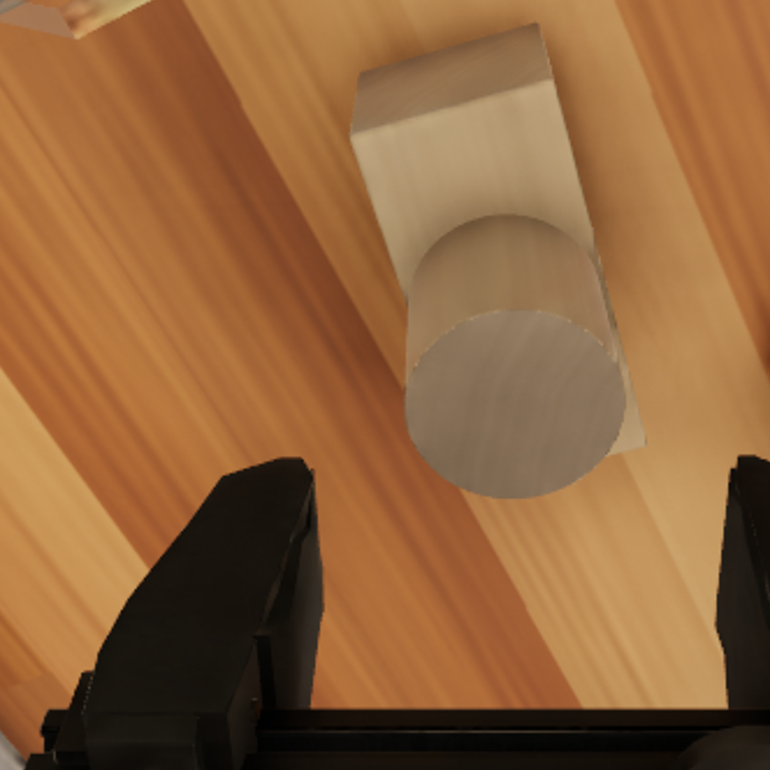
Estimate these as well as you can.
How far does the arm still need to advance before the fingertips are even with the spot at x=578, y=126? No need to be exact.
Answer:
6 cm.
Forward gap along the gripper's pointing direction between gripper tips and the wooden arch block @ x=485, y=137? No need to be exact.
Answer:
3 cm.
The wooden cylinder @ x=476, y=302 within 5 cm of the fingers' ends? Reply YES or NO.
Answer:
YES.
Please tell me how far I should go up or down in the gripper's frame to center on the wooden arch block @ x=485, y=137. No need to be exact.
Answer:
Up: 4 cm.
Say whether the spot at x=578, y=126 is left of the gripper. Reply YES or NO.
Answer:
NO.
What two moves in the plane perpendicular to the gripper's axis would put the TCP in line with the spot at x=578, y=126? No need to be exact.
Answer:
Right: 1 cm; up: 3 cm.
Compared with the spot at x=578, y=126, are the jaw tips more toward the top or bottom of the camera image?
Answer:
Bottom.
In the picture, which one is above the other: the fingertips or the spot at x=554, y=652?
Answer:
The fingertips.
